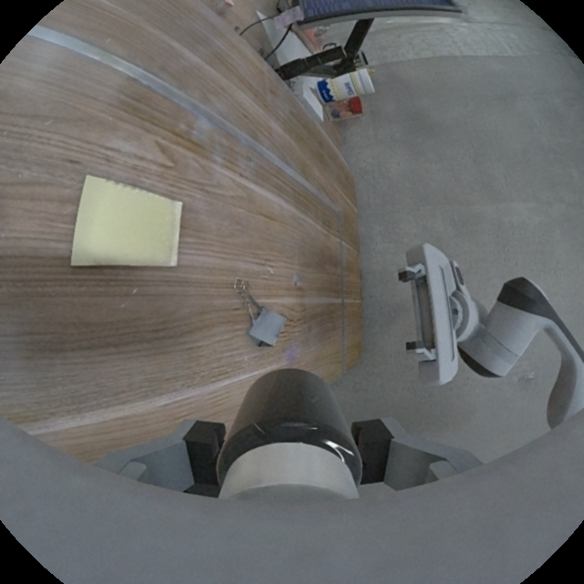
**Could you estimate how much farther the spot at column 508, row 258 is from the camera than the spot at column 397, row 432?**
approximately 0.590 m

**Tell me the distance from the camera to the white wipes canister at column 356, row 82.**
approximately 0.704 m

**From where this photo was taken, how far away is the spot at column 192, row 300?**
approximately 0.269 m

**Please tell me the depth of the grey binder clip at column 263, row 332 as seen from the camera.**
approximately 0.356 m

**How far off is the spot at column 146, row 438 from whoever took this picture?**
approximately 0.198 m

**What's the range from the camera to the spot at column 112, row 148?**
approximately 0.173 m

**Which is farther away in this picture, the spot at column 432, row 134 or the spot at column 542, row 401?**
the spot at column 432, row 134

